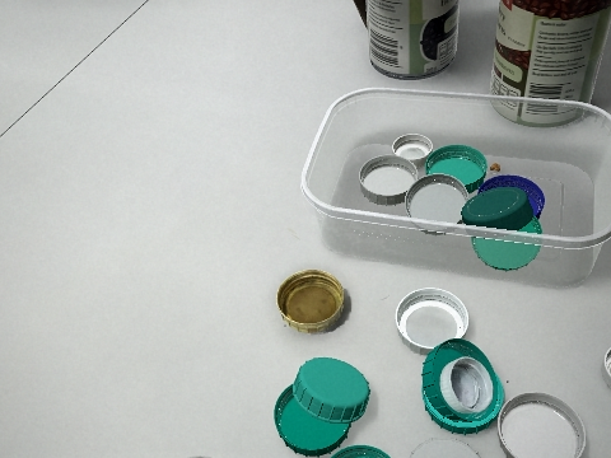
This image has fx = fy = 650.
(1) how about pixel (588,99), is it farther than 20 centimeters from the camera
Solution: yes
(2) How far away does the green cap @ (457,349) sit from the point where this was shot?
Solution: about 34.6 centimeters
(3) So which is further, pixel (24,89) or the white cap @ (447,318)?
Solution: pixel (24,89)
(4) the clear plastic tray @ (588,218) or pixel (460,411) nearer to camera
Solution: pixel (460,411)
